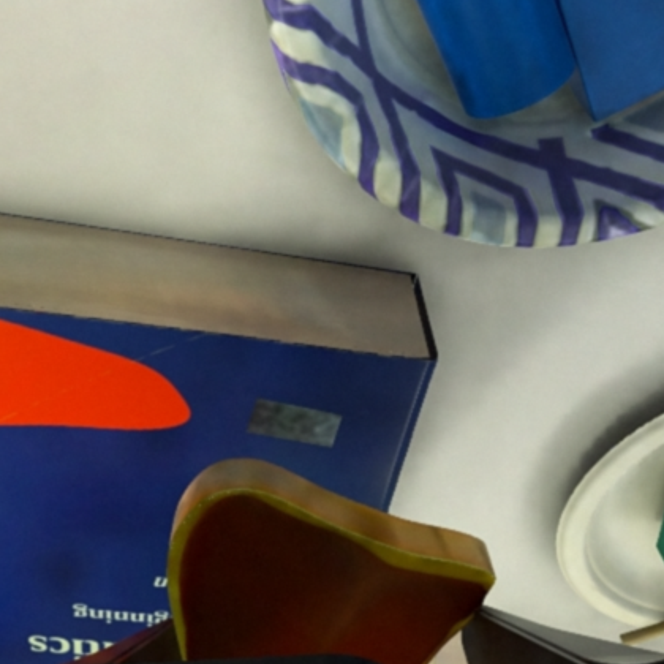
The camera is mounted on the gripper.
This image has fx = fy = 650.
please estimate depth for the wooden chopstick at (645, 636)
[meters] approx. 0.311 m
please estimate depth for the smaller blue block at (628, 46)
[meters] approx. 0.160 m
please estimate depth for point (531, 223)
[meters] approx. 0.168 m
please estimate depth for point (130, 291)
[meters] approx. 0.184 m
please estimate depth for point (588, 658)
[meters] approx. 0.092 m
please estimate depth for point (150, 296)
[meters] approx. 0.185 m
